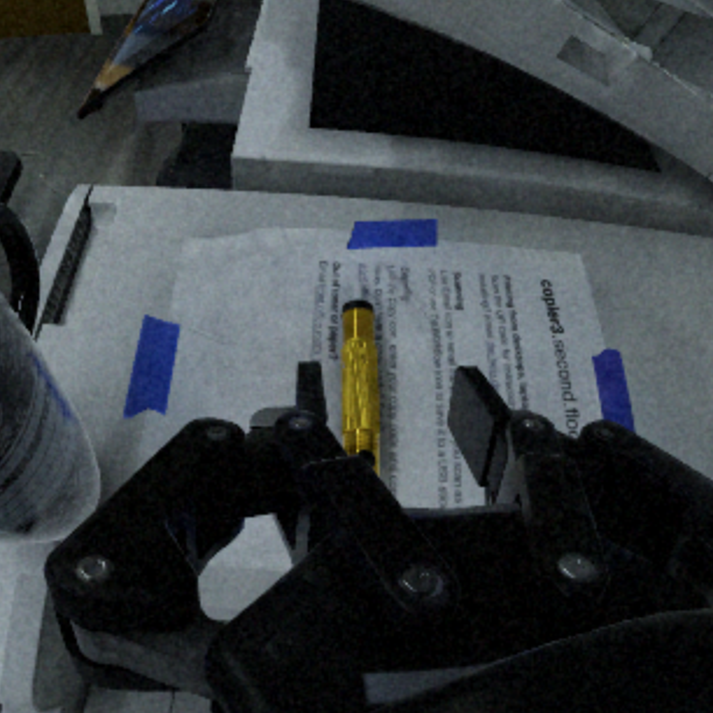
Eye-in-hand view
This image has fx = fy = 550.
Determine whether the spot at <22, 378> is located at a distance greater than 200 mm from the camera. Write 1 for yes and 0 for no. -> 0
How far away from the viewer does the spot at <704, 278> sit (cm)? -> 38.3 cm
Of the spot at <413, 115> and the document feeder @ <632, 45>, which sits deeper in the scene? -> The spot at <413, 115>
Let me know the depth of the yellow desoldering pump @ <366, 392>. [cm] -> 28.4 cm
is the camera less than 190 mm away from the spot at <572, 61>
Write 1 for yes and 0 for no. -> 0
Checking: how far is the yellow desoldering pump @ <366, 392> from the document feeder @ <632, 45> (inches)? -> 11.7 in
